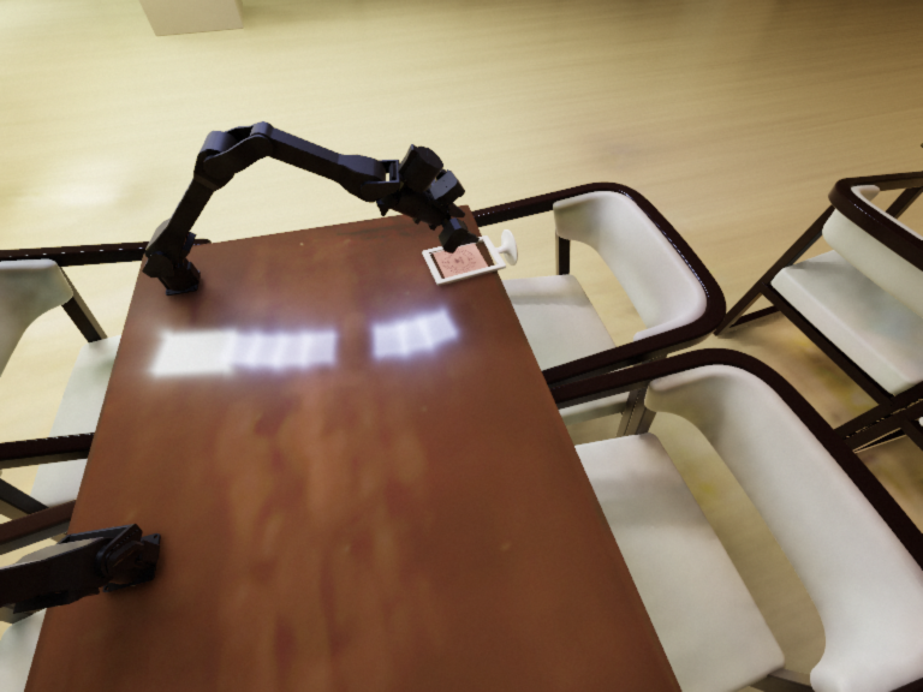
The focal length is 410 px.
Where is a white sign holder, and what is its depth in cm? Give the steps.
Location: (465, 260)
Edge pixels: (429, 268), (516, 246)
Span in pixels = √((516 − 429)² + (268 − 246)²) = 90 px
Actual span ≈ 21.3 cm
Distance = focal length × actual span / span in pixels = 410 × 21.3 / 90 = 97.0 cm
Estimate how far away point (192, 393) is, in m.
0.77
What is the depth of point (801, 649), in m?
1.17
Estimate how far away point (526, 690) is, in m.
0.53
